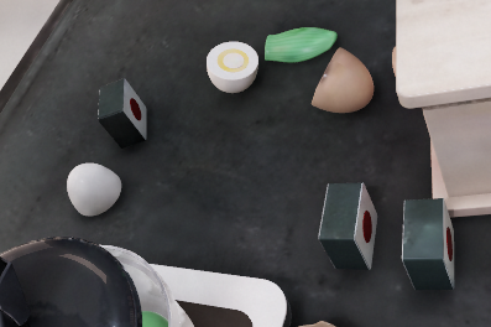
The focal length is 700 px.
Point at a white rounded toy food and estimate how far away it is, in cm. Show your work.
Location: (239, 61)
Edges: (206, 67), (258, 67)
Size in pixels = 258 - 206 = 52 px
Physical size ≈ 3.8 cm
Distance = focal length * physical size / size in pixels = 700 * 3.8 / 52 = 51.2 cm
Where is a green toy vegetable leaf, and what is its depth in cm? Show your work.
Location: (318, 43)
Edges: (264, 50), (336, 38)
Size in pixels = sqrt((336 - 264)^2 + (50 - 38)^2) = 73 px
Physical size ≈ 5.6 cm
Distance = focal length * physical size / size in pixels = 700 * 5.6 / 73 = 53.7 cm
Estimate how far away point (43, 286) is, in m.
0.29
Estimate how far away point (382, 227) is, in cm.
41.7
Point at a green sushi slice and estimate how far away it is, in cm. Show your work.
Location: (338, 235)
Edges: (342, 268), (353, 183)
Size in pixels = sqrt((353 - 342)^2 + (268 - 183)^2) = 86 px
Physical size ≈ 5.0 cm
Distance = focal length * physical size / size in pixels = 700 * 5.0 / 86 = 40.7 cm
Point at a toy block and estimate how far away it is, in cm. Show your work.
Location: (125, 120)
Edges: (110, 83), (133, 144)
Size in pixels = sqrt((133 - 110)^2 + (144 - 83)^2) = 65 px
Physical size ≈ 5.0 cm
Distance = focal length * physical size / size in pixels = 700 * 5.0 / 65 = 53.8 cm
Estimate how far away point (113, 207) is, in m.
0.51
